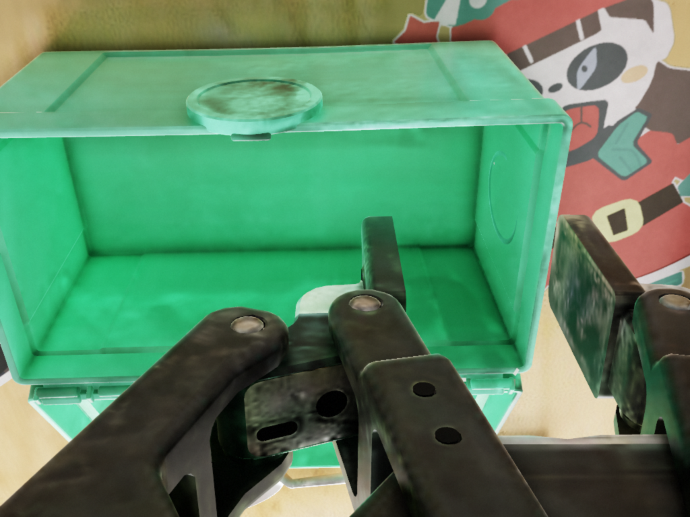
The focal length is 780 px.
The forward distance from the fingertips along the gripper's axis to point (122,137) is 7.0 cm.
To grasp point (77,231), the jaws have to slide left.
The gap from the gripper tips to point (79,190) is around 13.1 cm.
